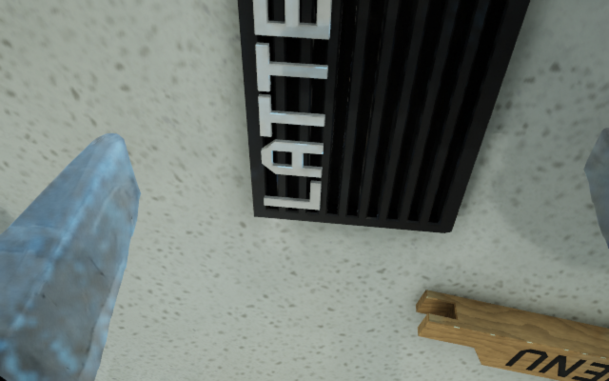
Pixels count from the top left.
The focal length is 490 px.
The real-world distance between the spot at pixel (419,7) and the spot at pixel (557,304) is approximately 17.3 centimeters.
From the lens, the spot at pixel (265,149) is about 17.2 centimeters away.
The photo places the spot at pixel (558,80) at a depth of 15.6 centimeters.
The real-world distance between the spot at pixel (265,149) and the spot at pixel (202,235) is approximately 7.4 centimeters.
